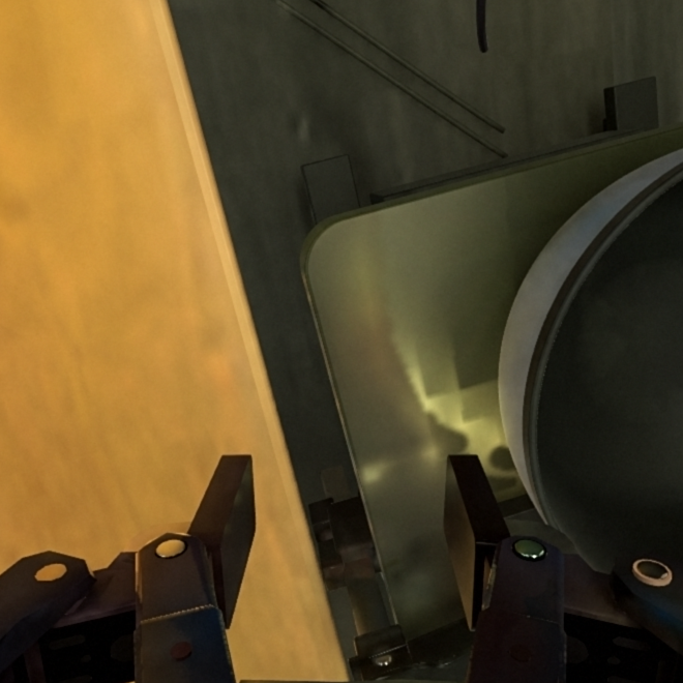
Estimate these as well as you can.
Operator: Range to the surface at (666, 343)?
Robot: It's roughly 11.1in from the lens.
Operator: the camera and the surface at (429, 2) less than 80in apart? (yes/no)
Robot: Yes.
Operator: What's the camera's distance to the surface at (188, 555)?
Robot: It's 4.2in away.
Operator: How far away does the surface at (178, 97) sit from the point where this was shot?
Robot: About 9.6in from the camera.
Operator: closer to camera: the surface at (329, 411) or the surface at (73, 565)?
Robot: The surface at (73, 565).
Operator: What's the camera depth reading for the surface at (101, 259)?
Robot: Depth: 10.1in.
